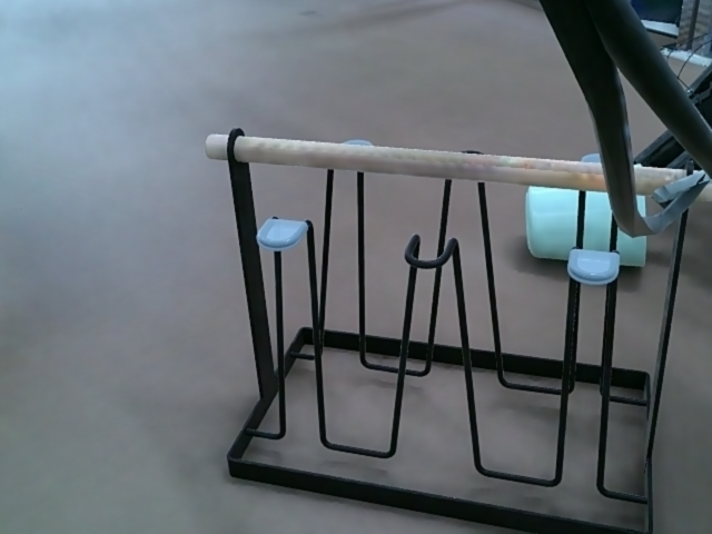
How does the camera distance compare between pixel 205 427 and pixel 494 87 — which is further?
pixel 494 87

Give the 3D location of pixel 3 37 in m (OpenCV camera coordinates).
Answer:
(-0.543, -0.354, 1.281)

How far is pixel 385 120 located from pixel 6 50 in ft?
2.111

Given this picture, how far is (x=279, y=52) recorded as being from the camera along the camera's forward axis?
1149 millimetres

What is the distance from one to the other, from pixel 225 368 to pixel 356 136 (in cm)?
39.8

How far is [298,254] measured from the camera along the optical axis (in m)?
0.677

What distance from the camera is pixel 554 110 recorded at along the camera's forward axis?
3.011 ft

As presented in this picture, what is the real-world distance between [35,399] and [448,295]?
0.294m

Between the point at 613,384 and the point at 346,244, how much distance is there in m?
0.256

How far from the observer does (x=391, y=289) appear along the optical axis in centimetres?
62.5

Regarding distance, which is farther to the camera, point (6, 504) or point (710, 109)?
point (710, 109)

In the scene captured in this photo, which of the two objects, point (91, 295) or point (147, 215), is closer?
point (91, 295)

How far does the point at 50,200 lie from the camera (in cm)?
78.1

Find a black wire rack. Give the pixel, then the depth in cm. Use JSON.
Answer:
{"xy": [350, 154], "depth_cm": 40.9}

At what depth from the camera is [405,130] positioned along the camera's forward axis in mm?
888

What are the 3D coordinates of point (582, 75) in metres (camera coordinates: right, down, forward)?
(0.025, -0.021, 0.091)

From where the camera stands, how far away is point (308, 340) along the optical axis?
568 millimetres

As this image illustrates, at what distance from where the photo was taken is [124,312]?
61.5cm
